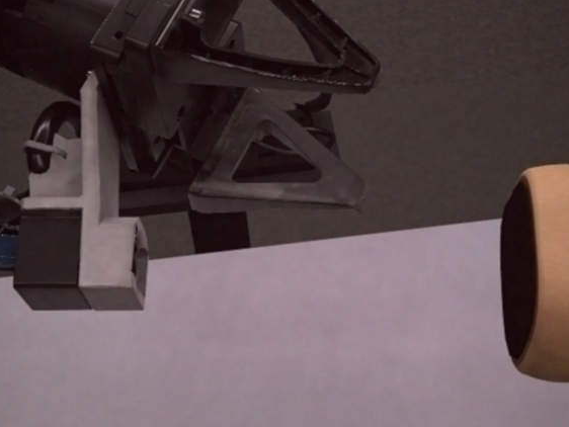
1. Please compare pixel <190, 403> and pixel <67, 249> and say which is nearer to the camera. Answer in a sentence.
Pixel <67, 249> is nearer the lens.
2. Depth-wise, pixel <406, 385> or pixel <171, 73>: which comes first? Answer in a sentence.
Pixel <171, 73> is in front.
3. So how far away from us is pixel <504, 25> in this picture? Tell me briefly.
Roughly 2204 mm.
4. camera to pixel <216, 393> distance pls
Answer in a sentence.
Pixel <216, 393> sits about 702 mm away.
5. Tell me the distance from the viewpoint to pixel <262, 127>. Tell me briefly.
Close to 464 mm.
